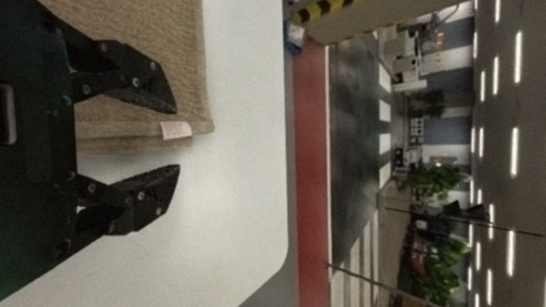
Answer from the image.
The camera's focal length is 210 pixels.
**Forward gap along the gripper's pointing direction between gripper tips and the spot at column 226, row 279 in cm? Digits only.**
8.1

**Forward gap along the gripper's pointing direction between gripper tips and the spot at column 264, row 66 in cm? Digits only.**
15.7

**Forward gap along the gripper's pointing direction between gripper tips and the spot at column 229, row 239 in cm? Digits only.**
8.7

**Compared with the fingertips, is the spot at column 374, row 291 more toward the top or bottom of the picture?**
bottom

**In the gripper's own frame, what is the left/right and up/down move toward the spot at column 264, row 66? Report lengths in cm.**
8.0 to the right, 12.1 up

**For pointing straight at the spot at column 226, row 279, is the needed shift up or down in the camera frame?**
down

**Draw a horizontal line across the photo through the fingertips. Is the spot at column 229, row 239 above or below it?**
below

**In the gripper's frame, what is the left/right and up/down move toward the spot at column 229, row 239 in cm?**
3.5 to the right, 13.9 down

